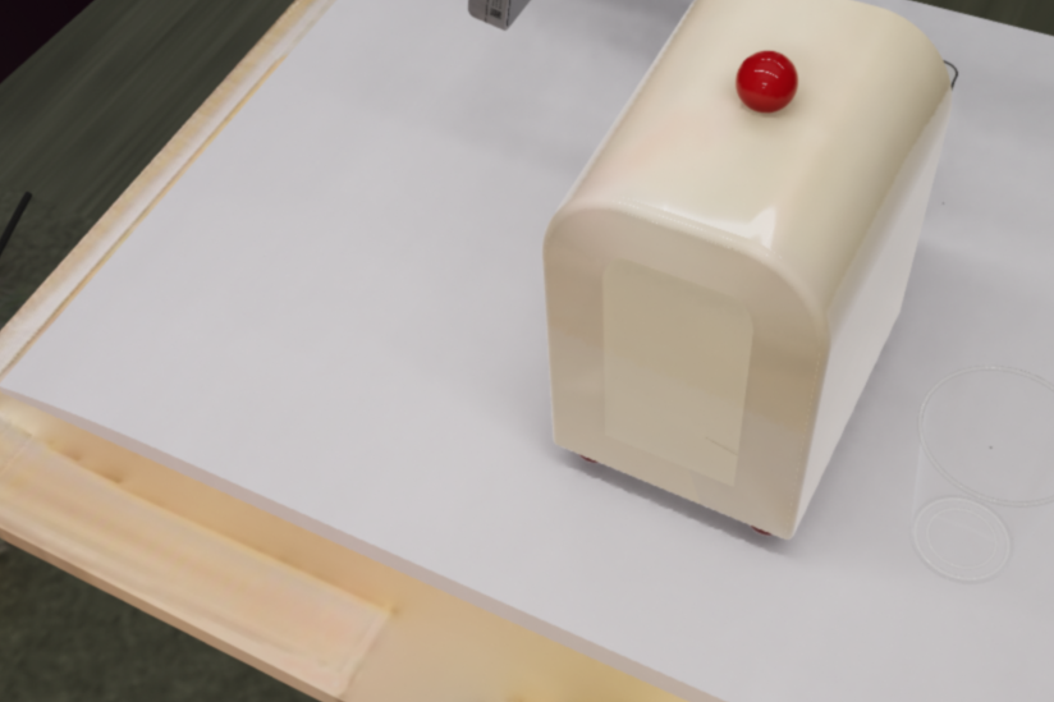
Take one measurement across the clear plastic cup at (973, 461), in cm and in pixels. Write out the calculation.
Physical size: about 6.8 cm
Edges: (918, 414), (1042, 520)
Apparent size = sqrt((1042 - 918)^2 + (520 - 414)^2) = 163 px
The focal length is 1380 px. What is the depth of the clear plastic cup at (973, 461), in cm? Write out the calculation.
Distance = focal length * physical size / apparent size = 1380 * 6.8 / 163 = 57.6 cm
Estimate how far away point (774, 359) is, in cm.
54.9
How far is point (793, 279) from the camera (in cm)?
51.1
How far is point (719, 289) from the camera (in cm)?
53.4
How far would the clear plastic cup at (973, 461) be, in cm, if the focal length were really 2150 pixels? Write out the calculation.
Distance = focal length * physical size / apparent size = 2150 * 6.8 / 163 = 89.7 cm
